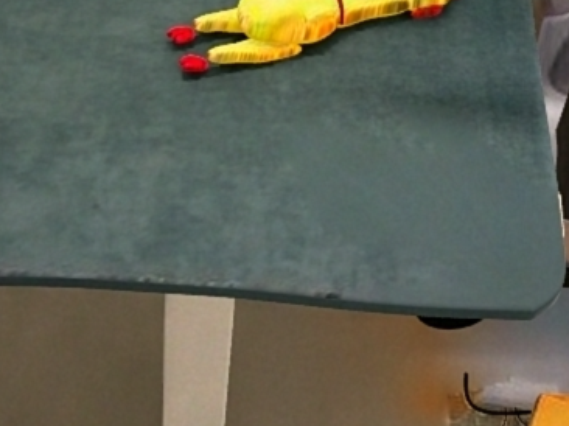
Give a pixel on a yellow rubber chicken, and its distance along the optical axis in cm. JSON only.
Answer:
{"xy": [279, 3], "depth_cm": 146.1}

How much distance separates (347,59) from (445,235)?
0.253 m

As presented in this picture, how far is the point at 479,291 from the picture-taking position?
4.321ft

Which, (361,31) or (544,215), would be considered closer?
(544,215)

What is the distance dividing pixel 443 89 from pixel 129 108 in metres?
0.337

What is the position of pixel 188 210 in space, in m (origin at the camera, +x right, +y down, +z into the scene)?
(-0.094, -0.002, 1.352)

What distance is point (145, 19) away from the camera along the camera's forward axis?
59.70 inches

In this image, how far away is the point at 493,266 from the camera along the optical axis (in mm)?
1337

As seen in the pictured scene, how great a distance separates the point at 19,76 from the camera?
144.8 centimetres

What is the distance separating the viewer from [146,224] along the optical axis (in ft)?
4.386

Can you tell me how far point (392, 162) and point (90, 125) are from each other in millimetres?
313

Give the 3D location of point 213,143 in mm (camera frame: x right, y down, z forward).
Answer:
(-73, -71, 1409)

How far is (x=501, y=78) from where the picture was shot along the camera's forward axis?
149.9cm

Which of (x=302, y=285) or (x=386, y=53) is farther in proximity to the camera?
(x=386, y=53)

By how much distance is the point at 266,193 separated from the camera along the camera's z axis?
1373mm

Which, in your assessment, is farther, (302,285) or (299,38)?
(299,38)

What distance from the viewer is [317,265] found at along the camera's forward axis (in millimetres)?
1322

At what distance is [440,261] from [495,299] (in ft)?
0.210
